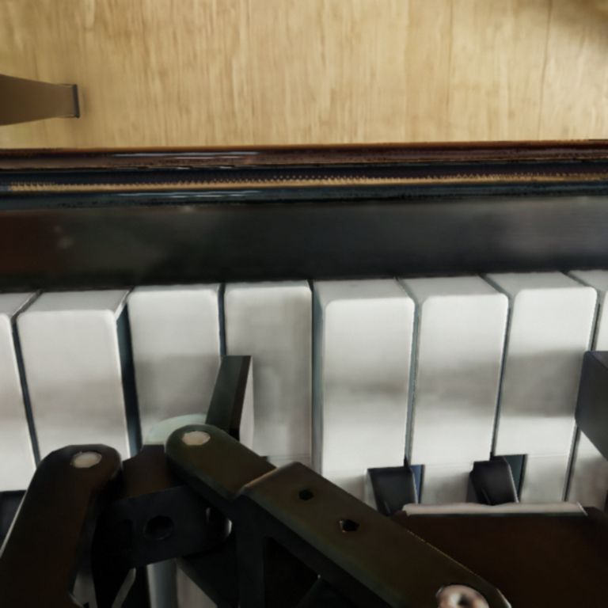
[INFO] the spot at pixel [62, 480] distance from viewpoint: 10 centimeters
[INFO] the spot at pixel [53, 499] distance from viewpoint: 10 centimeters
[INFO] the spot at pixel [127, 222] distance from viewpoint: 15 centimeters
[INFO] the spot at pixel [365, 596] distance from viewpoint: 8 centimeters
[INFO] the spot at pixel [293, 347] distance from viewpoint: 16 centimeters
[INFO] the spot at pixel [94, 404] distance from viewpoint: 15 centimeters
